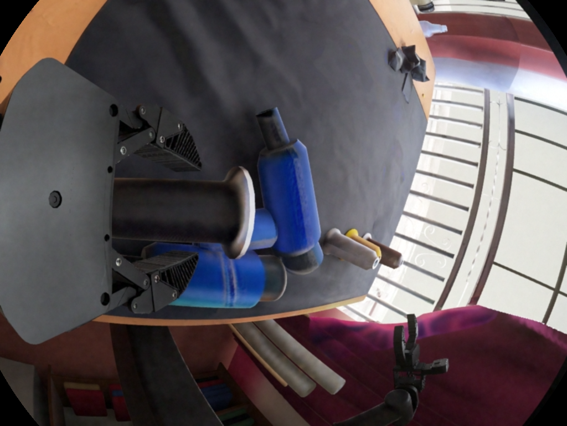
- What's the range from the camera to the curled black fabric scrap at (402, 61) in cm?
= 47.2
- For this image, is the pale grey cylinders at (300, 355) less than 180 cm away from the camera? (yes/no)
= Yes
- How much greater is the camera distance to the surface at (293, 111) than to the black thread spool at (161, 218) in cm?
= 16.8
